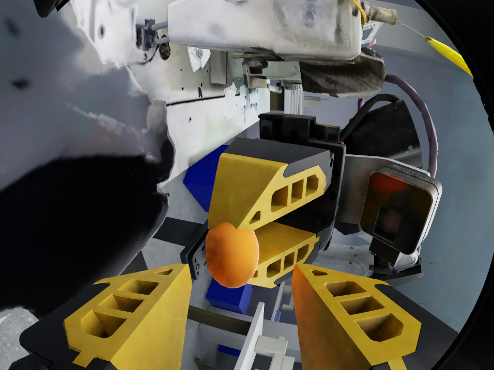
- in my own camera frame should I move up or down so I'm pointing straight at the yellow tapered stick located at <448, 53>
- up
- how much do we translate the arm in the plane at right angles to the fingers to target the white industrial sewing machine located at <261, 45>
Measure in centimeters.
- right: 1.7 cm, up: 11.1 cm
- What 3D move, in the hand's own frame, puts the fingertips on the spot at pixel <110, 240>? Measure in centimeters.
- left: 13.0 cm, down: 5.9 cm, forward: 9.4 cm
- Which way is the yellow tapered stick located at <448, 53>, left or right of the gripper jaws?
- right
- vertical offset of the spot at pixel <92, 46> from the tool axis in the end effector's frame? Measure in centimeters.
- up: 12.1 cm
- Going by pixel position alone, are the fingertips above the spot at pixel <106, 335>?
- yes
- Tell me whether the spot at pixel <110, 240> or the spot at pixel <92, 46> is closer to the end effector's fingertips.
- the spot at pixel <110, 240>
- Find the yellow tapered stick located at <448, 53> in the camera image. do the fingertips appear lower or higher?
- lower
